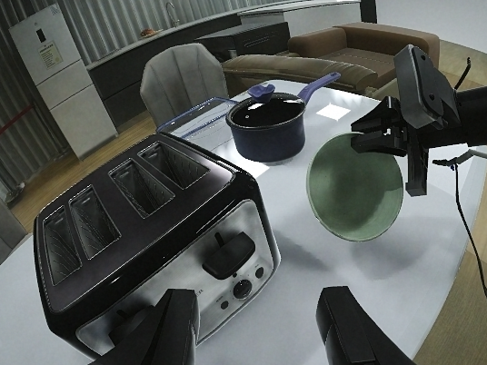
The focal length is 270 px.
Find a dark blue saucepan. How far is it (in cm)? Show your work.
Pixel: (246, 146)
Endpoints: (233, 139), (305, 137)
Span in pixels = sqrt((305 - 233)^2 + (139 - 137)^2) = 72 px
True span ≈ 14.9 cm
Depth = focal length * true span / span in pixels = 270 * 14.9 / 72 = 55.9 cm
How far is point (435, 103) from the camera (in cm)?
14.8
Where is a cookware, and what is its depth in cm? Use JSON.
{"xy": [254, 115], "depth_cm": 48.3}
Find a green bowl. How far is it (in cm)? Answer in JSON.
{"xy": [335, 169], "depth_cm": 33.3}
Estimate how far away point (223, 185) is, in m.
0.243
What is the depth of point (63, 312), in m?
0.184
